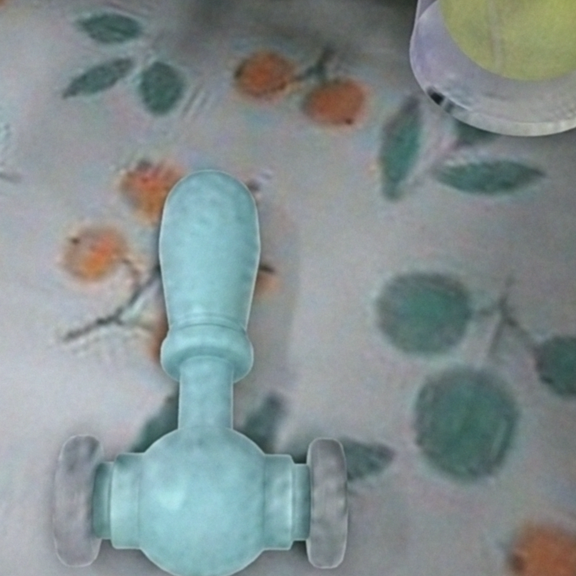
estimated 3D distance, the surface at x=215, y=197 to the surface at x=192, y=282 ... 3 centimeters
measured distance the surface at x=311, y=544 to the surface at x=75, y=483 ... 6 centimeters
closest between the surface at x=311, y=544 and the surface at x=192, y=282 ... the surface at x=311, y=544
